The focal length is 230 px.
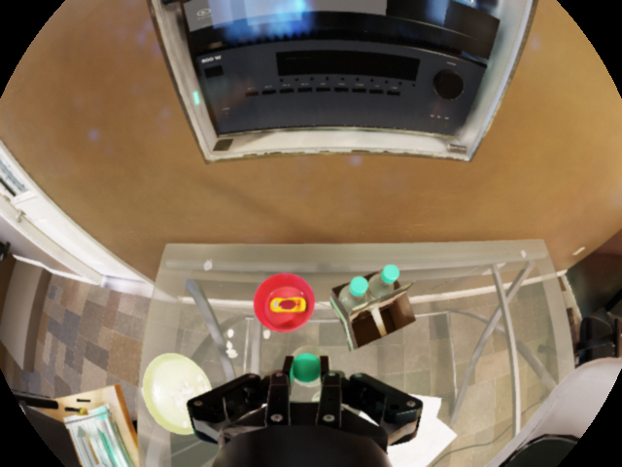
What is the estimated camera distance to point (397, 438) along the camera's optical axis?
3.33 inches

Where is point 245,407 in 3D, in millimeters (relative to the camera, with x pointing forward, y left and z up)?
(126, 45, -120)

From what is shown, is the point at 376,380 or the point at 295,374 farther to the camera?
the point at 295,374

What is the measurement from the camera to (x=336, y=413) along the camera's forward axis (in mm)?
92

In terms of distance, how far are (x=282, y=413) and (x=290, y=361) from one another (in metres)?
0.083

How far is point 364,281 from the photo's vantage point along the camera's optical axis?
0.328 m

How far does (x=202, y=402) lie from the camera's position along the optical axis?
0.318 feet

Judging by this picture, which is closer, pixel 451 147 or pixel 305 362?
pixel 305 362

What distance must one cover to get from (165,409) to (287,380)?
1.529ft

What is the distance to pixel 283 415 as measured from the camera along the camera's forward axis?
89mm

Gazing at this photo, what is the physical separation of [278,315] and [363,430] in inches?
15.73

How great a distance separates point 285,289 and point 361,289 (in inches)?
8.59

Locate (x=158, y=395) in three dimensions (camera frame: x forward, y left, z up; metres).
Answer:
(0.355, 0.341, -0.363)

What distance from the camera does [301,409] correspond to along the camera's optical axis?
105 mm

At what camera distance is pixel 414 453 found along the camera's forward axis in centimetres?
27.9

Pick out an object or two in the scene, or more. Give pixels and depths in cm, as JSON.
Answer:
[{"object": "box", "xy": [371, 321], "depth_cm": 45.2}, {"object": "yellow-orange toy", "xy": [282, 305], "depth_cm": 45.7}, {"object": "green plate", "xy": [162, 371], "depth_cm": 38.7}, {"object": "red bowl", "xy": [289, 282], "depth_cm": 48.7}]

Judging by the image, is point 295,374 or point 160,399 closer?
point 295,374

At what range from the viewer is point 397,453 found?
0.283 m
